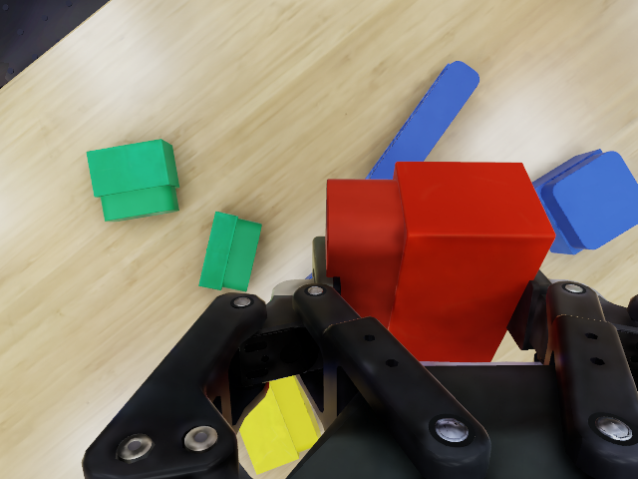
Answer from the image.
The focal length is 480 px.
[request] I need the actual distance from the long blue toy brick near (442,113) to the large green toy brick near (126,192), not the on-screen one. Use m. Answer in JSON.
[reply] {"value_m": 0.265}
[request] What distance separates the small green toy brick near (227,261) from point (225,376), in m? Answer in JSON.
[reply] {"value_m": 0.300}
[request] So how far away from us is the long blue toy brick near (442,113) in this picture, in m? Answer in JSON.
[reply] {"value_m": 0.386}
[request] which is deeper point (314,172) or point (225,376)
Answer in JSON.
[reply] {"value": "point (314,172)"}
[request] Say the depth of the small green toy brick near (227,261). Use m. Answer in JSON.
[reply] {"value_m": 0.397}
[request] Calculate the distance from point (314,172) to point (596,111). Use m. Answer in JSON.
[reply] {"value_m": 0.255}
